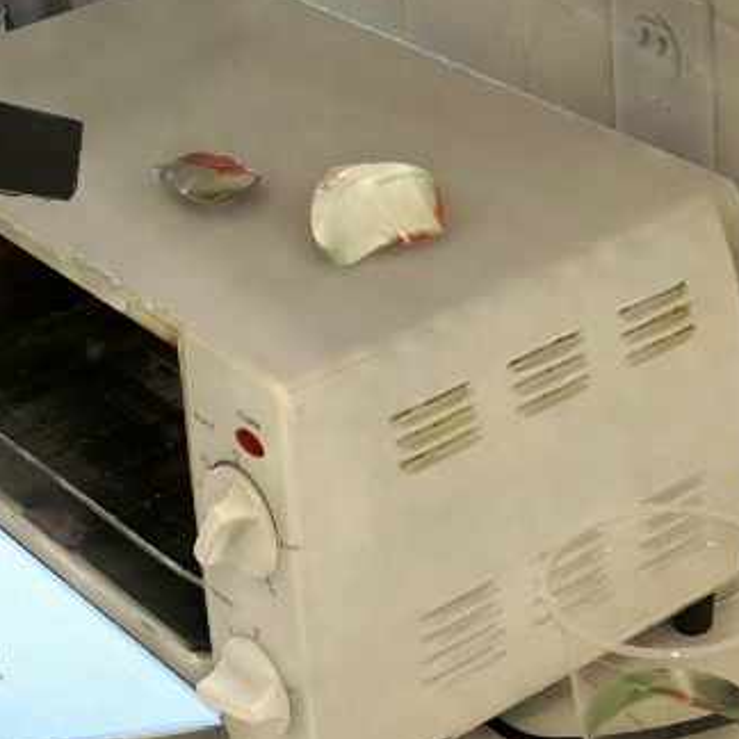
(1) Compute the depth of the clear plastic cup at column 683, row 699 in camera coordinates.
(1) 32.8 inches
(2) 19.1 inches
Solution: (1) 32.8 inches
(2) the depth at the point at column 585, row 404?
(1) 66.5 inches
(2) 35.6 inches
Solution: (2) 35.6 inches
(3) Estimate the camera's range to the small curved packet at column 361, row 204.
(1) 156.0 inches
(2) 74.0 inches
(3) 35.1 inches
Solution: (3) 35.1 inches
